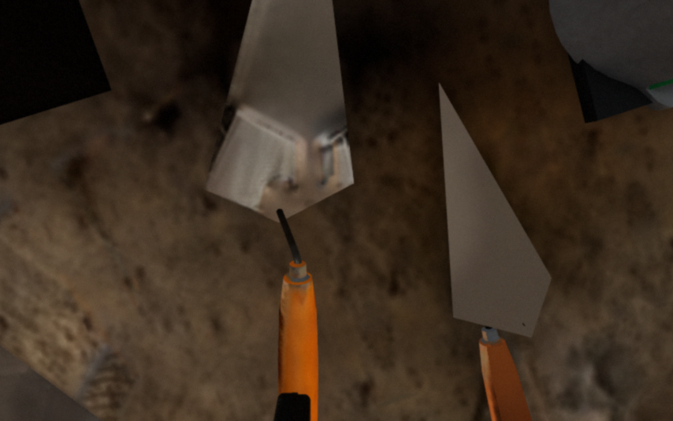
please estimate depth for the point at (652, 99)
Tell me briefly.
Depth: 0.262 m.
Tell me whether the point at (668, 15) is closer to the camera than the point at (645, 91).
Yep.
What's the depth to the point at (286, 164)? Answer in a sentence.
The depth is 0.228 m.
distance from camera to the point at (257, 118)? Answer in a sentence.
That's 0.207 m.
Guess how far the point at (473, 321) is from the lens. Answer in a sentence.
I'd estimate 0.240 m.
the point at (340, 184) further than 0.2 m from cam
Yep.
